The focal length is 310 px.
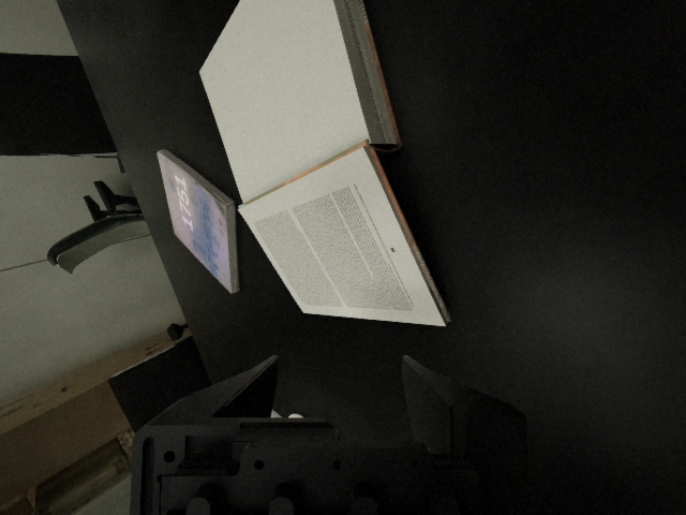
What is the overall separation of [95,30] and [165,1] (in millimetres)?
443

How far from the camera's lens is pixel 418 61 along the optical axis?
23.6 centimetres

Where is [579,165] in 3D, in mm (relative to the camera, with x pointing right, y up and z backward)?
(145, 56, -189)

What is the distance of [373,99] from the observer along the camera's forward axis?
252 millimetres

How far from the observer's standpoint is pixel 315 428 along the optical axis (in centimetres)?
9.3

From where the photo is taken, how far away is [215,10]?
38.8 centimetres

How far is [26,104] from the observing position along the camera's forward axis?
1.17 meters

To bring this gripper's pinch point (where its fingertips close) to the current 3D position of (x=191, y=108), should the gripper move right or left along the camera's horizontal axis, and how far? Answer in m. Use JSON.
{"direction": "left", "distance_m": 0.256}

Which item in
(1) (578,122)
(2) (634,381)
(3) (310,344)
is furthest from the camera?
(3) (310,344)

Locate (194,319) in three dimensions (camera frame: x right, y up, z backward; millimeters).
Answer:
(-479, -199, -996)

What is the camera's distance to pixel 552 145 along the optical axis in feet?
0.64

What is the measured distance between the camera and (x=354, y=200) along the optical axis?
27.6cm

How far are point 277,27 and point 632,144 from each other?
285 mm

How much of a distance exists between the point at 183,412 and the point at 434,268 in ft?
0.77

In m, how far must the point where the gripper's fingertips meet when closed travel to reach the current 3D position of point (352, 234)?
0.15

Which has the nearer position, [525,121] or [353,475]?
[353,475]

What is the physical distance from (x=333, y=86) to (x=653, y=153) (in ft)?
0.70

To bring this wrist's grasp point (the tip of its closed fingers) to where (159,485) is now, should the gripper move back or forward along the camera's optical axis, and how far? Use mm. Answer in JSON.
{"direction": "back", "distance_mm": 85}

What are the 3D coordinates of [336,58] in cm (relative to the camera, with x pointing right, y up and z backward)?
(-0.6, 15.7, -24.4)

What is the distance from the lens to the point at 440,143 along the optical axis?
0.804 ft

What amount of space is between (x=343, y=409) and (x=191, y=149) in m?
0.54

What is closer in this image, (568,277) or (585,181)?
(585,181)

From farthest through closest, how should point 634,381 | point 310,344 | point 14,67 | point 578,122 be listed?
1. point 14,67
2. point 310,344
3. point 634,381
4. point 578,122

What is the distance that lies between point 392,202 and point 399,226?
21 mm

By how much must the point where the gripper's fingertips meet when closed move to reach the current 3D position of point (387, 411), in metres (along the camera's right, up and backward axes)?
(0.062, -0.146, -0.242)

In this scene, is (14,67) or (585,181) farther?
(14,67)

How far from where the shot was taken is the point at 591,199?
0.625 ft
